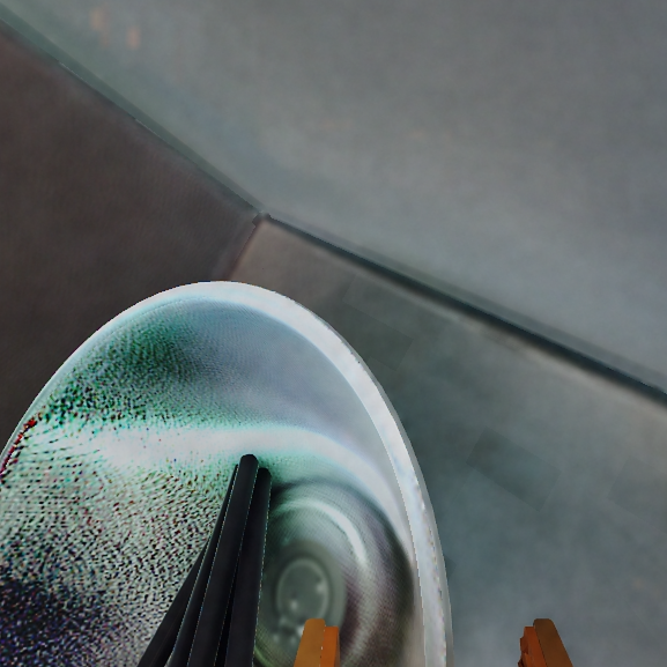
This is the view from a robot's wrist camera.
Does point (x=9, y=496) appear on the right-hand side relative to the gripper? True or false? false
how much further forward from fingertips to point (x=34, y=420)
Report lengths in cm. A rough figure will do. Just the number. 10
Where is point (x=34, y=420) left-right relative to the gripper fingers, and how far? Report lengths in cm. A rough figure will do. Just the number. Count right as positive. -15
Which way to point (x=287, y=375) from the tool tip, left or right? left
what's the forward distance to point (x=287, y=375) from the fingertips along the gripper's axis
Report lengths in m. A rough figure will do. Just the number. 0.09
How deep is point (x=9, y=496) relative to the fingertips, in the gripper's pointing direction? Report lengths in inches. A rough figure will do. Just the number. 4
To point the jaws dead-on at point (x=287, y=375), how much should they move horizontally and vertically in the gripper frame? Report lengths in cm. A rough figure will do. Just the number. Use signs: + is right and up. (-5, 3)
